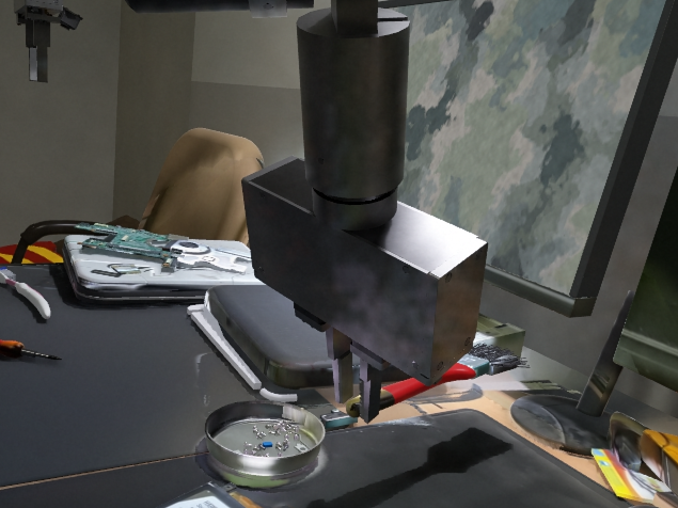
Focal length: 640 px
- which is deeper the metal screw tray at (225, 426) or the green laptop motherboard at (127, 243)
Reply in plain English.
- The green laptop motherboard is further.
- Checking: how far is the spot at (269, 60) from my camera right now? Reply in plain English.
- The spot at (269, 60) sits about 55.9 inches away.
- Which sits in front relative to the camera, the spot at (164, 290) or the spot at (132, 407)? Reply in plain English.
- The spot at (132, 407) is in front.
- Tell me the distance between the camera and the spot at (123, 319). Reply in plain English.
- The depth is 28.9 inches.
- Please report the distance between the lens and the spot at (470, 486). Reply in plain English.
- Looks like 18.6 inches.
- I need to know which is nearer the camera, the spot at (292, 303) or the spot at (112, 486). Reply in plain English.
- Going with the spot at (112, 486).
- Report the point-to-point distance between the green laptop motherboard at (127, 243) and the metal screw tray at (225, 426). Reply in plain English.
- Approximately 17.8 inches.
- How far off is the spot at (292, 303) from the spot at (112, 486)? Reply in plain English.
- Approximately 13.6 inches.
